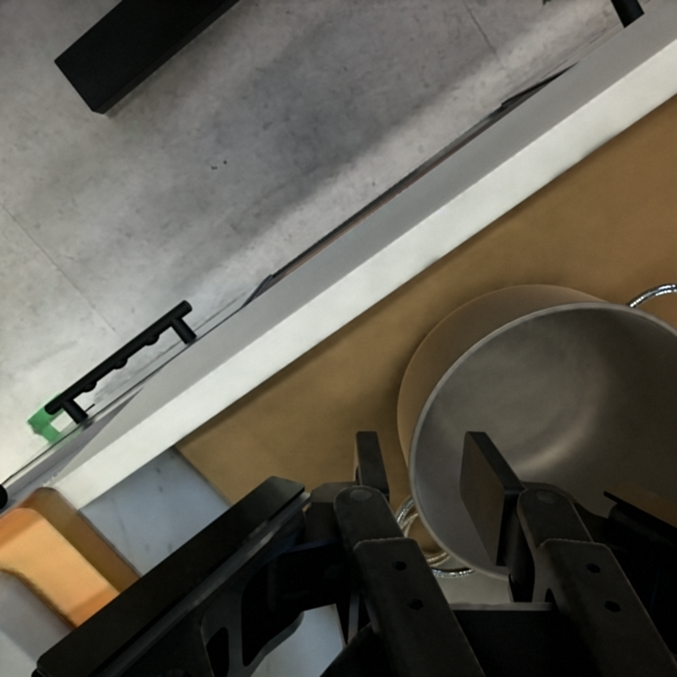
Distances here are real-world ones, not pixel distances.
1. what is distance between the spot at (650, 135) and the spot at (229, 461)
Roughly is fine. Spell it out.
nine inches
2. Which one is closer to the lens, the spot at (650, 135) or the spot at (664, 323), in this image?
the spot at (664, 323)
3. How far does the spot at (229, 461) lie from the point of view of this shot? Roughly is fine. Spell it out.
ten inches
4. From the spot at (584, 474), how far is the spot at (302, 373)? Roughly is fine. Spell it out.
six inches
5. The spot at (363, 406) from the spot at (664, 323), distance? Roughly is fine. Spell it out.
five inches
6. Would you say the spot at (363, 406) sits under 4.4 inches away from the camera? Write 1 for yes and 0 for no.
0
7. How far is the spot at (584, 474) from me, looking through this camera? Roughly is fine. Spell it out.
ten inches
